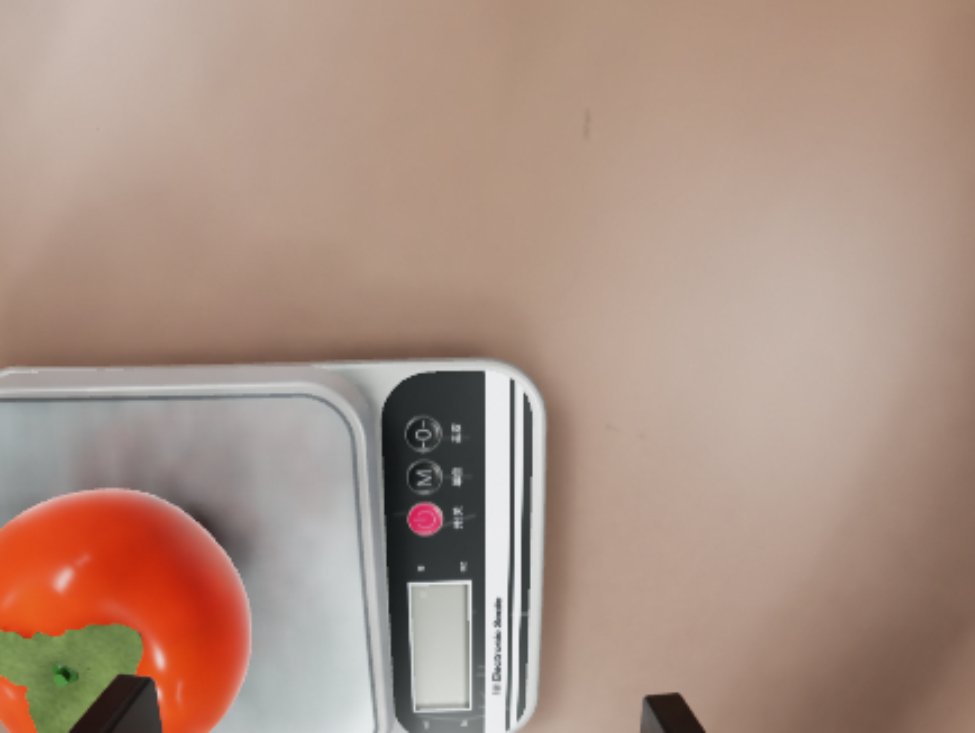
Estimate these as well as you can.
Q1. Side of the surface at (726,513) with respect to the end effector: left or right?
A1. right

Q2. From the fingertips, how far forward (along the gripper axis) is the surface at (726,513) (centimetres)? Number only.
A2. 12.9

Q3. The surface at (821,695), relative to the gripper: left side or right side?
A3. right

Q4. remaining end effector advance to the surface at (821,695) (centimetres)? Number only.
A4. 13.8

Q5. Is the surface at (598,252) still farther away than 30 cm along the line the tool tip is pointing?
A5. No

Q6. Sideways move to line up with the surface at (598,252), please. Answer in centimetres.
A6. right 6.2

